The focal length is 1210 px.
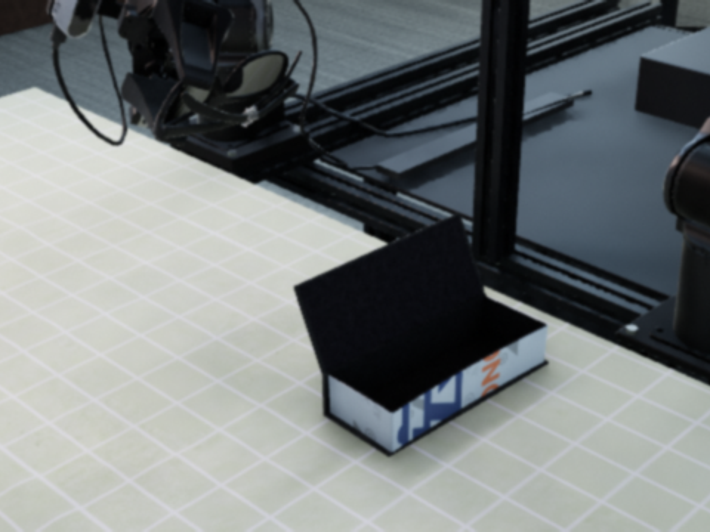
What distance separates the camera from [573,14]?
176.6 cm

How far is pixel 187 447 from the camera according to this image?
0.833m

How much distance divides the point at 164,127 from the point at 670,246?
57.4cm

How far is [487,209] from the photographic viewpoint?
1.143m

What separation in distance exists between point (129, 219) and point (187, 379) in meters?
0.287

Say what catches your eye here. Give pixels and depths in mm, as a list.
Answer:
- black glasses [179, 108]: 829 mm

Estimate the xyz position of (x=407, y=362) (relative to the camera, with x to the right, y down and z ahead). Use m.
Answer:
(0.039, 0.072, 0.904)

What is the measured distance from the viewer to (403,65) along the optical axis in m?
1.568

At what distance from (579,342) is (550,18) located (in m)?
0.899

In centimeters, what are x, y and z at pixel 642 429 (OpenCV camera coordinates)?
(19.9, 11.3, 84.7)

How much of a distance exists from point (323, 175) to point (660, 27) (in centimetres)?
70.1

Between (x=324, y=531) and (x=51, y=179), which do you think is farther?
(x=51, y=179)

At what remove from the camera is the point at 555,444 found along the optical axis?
83.3cm

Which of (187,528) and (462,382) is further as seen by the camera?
(462,382)

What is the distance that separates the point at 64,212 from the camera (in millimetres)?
1162

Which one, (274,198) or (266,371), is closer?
(266,371)

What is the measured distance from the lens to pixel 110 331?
3.170 ft

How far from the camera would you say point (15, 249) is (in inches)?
43.07
